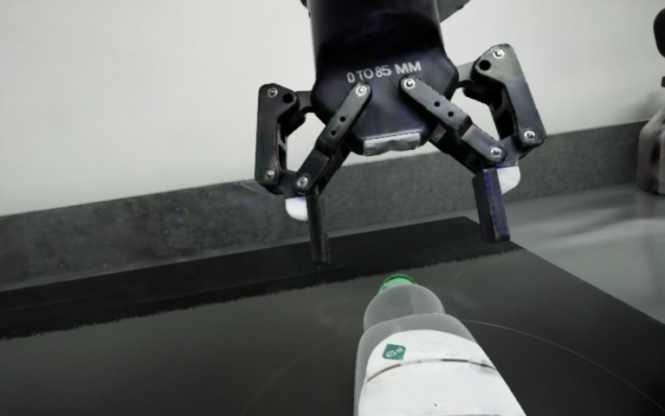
As far as I can tell, the spot at 560,201 is 57.3 centimetres from the camera.
The straight-line distance between the spot at 163,235 and the spot at 160,157 is 11.7 centimetres.
Relative to the camera, the spot at 160,157 is deeper than the spot at 658,389 by 34.8 centimetres.
